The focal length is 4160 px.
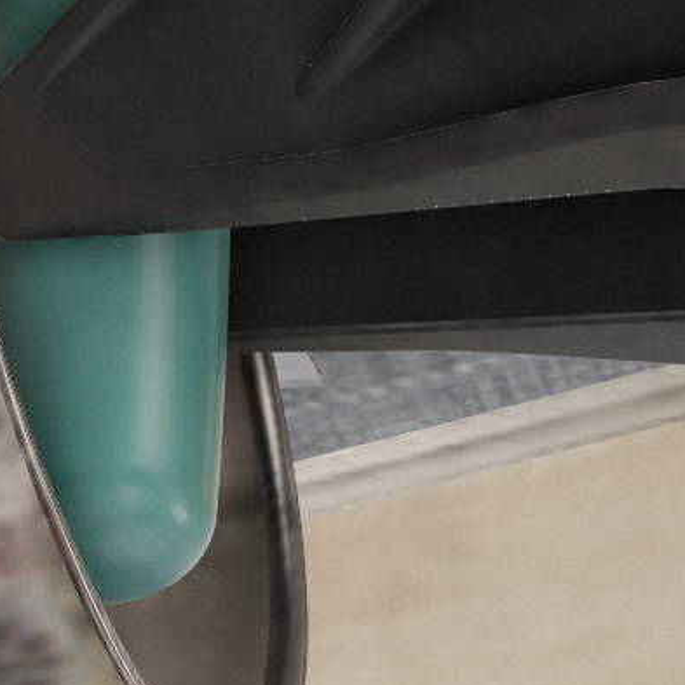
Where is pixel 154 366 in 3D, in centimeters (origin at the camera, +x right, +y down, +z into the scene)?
(-1.7, 0.2, 37.8)

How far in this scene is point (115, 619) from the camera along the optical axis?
42.8 cm

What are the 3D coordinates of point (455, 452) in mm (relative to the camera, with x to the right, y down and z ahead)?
(14, 14, 517)

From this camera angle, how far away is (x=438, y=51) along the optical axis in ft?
1.225

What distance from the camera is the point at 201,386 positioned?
0.382m

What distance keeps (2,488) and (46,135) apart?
0.042m

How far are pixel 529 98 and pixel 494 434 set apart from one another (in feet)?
0.504

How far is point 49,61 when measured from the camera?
0.385m

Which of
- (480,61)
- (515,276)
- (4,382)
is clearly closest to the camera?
(4,382)

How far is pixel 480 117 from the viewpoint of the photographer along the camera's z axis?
14.55 inches

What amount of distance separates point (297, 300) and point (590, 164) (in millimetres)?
47

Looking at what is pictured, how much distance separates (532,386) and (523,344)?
0.295 meters

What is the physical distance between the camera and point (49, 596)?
36.0 centimetres

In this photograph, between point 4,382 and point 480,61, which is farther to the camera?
point 480,61

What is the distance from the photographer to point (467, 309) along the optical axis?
0.396 m

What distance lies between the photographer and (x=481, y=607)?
0.530m

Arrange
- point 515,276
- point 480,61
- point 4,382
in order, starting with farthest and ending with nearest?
point 515,276
point 480,61
point 4,382

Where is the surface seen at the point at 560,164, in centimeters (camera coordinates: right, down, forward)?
(1.9, -1.5, 36.3)

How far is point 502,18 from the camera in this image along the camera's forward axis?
1.223ft

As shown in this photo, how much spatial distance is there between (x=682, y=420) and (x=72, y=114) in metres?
0.141
